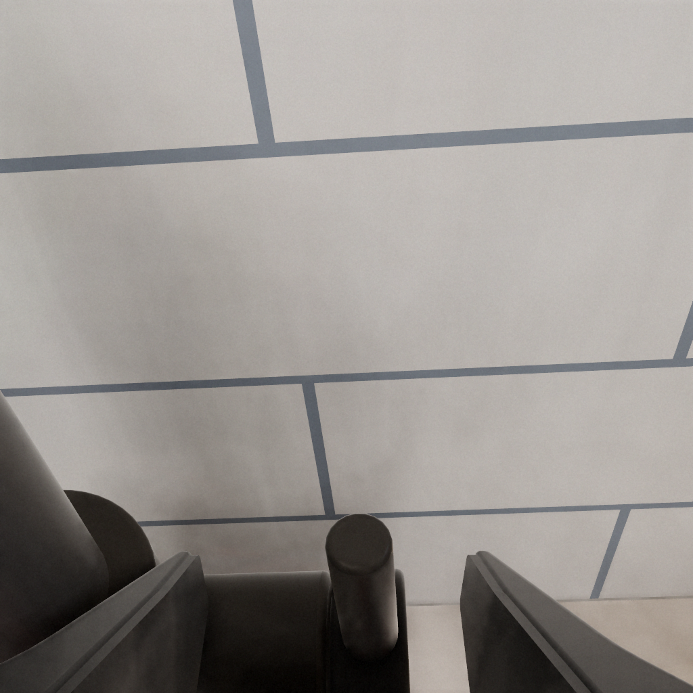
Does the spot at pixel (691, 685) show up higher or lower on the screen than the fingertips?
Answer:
lower
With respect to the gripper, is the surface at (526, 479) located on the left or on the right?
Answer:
right
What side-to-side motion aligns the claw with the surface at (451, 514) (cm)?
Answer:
1.9 right
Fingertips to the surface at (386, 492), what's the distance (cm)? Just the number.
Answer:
2.9
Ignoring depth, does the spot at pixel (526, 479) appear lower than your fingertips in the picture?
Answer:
no
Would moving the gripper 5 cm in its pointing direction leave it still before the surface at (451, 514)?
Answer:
no
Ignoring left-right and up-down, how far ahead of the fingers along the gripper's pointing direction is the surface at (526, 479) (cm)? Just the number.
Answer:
2.4
